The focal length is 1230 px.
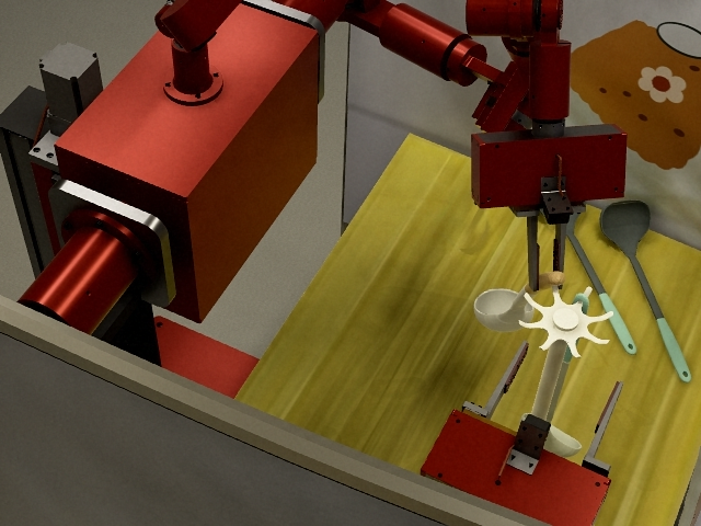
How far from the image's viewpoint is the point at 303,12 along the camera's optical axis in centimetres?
151.1

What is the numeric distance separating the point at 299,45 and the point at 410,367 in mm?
548

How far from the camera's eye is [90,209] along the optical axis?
1.319 m

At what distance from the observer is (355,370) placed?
177.6 centimetres

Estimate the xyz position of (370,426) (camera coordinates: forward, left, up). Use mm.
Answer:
(1718, -28, -229)

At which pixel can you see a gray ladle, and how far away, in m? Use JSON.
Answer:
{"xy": [635, 221], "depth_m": 1.953}

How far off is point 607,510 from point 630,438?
0.395ft

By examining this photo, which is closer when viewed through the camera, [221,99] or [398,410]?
[221,99]

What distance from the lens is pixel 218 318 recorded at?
2744mm

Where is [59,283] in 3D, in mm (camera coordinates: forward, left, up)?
(1275, 301, -21)

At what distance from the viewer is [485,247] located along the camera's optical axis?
1931mm

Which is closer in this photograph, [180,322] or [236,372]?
[236,372]

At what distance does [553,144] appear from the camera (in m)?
1.322

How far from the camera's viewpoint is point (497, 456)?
3.808 feet

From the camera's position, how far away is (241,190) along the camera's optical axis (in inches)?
56.21

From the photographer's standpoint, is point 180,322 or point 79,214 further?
point 180,322

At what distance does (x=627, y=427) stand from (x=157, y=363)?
786 millimetres

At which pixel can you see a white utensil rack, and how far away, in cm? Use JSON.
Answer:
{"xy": [559, 324], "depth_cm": 132.3}

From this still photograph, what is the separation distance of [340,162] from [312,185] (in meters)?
0.104
